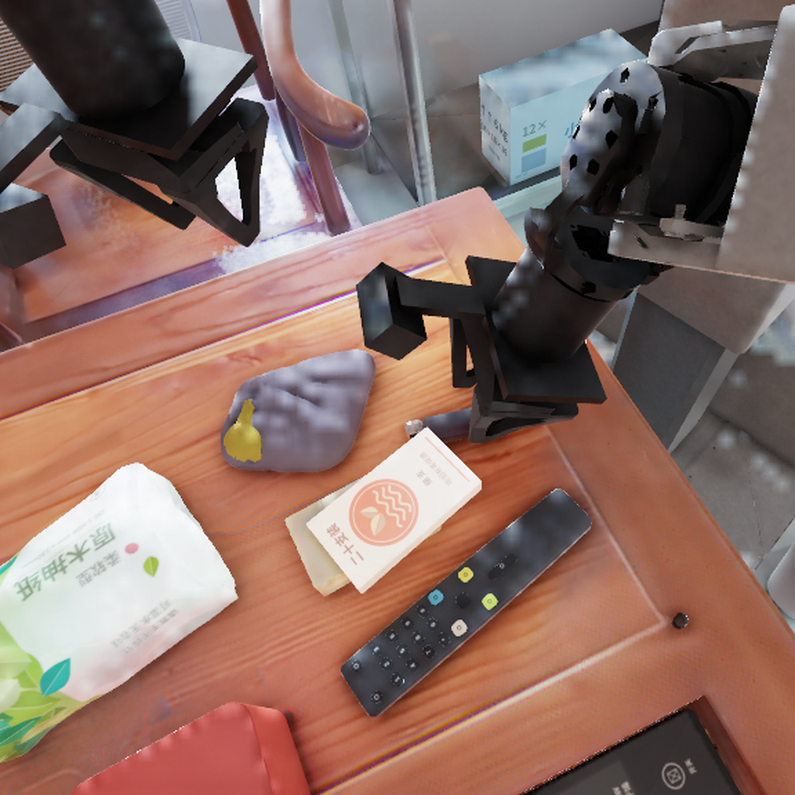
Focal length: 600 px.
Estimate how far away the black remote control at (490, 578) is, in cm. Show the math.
Physical size ≈ 17.8 cm
Endpoints: (354, 695), (578, 504)
Apparent size = √((578 − 354)² + (695 − 504)²) = 294 px
Depth = focal length × physical size ÷ apparent size = 600 × 17.8 ÷ 294 = 36.3 cm
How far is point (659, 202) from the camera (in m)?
0.25
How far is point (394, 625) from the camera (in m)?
0.36
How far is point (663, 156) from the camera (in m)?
0.23
